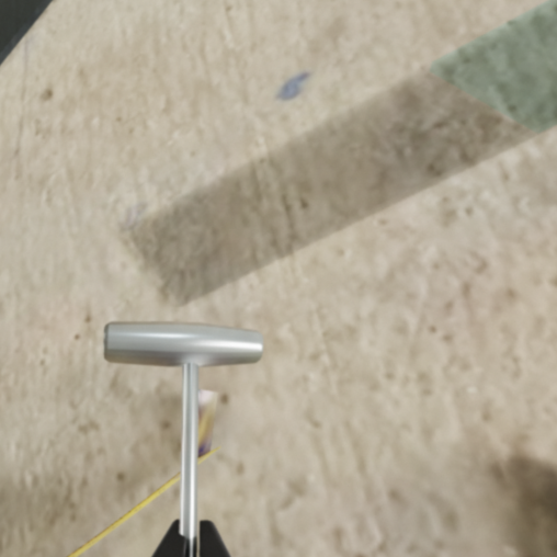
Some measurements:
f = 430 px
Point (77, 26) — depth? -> It's 27.8 centimetres away.
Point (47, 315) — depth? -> It's 18.4 centimetres away.
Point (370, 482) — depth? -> It's 14.0 centimetres away.
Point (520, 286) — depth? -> It's 17.1 centimetres away.
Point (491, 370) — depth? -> It's 15.7 centimetres away.
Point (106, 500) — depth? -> It's 14.0 centimetres away.
